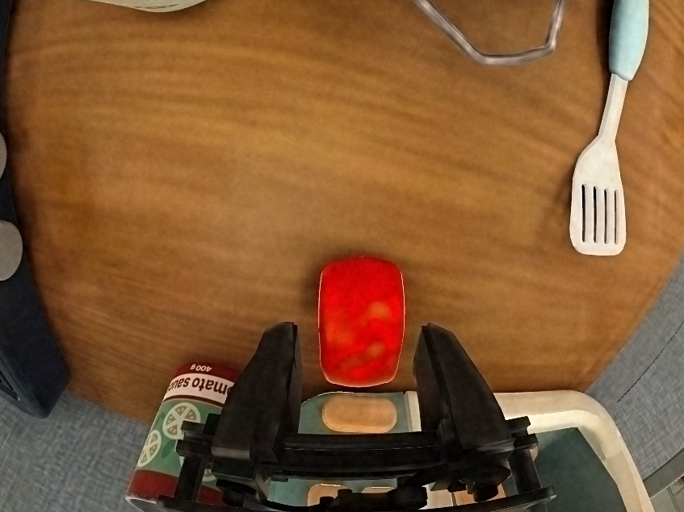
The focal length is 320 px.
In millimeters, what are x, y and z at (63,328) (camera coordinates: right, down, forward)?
(-180, 46, 148)

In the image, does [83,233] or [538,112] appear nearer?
[538,112]

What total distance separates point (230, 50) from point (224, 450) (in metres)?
0.112

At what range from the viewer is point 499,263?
0.120 meters

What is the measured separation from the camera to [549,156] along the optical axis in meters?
0.097

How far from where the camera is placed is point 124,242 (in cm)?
11.7

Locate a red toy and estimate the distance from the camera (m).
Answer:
[362,284], 0.101 m

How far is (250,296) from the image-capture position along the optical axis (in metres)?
0.129

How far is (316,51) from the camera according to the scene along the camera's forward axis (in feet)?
0.273

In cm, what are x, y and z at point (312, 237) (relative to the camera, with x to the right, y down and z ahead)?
(-1.1, -0.7, 11.5)

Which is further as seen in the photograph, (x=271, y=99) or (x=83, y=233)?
(x=83, y=233)

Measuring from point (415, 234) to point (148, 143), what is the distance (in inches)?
4.10

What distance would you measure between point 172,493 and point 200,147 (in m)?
0.132

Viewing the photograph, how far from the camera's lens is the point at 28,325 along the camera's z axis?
123mm

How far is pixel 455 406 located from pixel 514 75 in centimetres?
10.4

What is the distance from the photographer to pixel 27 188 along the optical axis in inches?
3.98

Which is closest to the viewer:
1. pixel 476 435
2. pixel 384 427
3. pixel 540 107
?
pixel 476 435

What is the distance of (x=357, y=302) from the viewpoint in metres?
0.099
